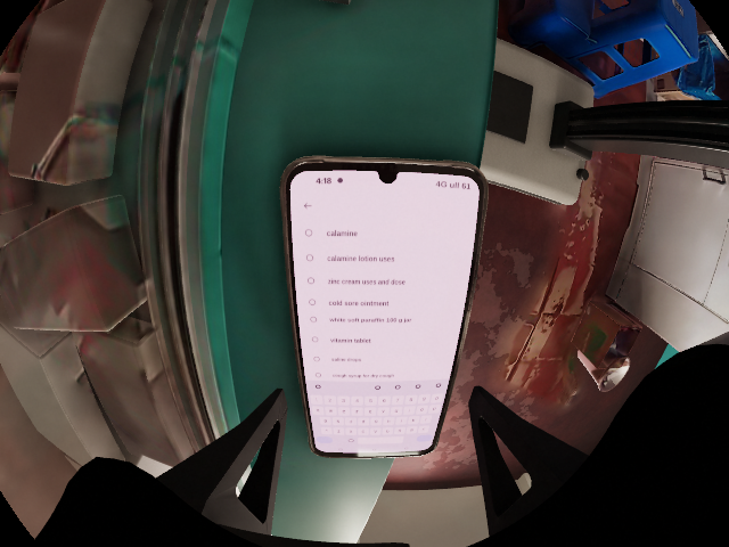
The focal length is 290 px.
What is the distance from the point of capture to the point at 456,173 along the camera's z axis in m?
0.098

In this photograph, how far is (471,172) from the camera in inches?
3.85

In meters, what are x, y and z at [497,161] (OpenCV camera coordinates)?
(0.391, -0.331, 0.758)

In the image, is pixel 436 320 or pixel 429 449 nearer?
pixel 436 320

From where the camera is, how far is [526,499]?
0.218 ft

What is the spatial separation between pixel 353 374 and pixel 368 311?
3.4 cm

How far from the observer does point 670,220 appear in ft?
2.467

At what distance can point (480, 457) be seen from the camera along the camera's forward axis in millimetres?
107

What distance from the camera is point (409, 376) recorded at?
0.131m

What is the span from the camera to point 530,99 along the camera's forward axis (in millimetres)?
676

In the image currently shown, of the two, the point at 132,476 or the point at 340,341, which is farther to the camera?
the point at 340,341

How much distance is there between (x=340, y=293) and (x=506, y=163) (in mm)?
847

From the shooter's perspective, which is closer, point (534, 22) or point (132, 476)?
point (132, 476)

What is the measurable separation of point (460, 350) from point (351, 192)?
84 mm

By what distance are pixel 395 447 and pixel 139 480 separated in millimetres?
172

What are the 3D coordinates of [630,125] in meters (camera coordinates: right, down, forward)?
(0.609, -0.338, 0.408)

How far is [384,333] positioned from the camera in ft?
0.398
